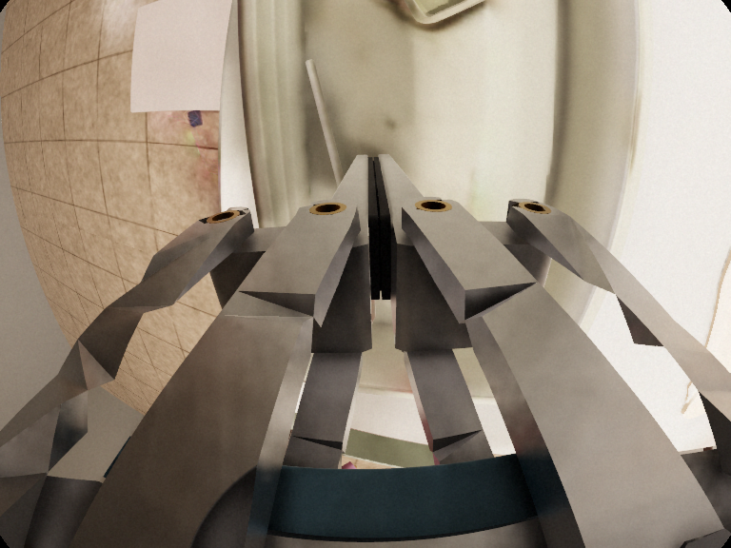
camera to the spot at pixel <582, 101> distance pls
Give it in centimeters. No need to be exact.
Answer:
~9 cm
Check which of the spot at pixel <505, 28> and the spot at pixel <186, 423> is farther from the camera.
Answer:
the spot at pixel <505, 28>
which is deeper the spot at pixel <455, 395> or the spot at pixel <584, 327>
Answer:
the spot at pixel <584, 327>
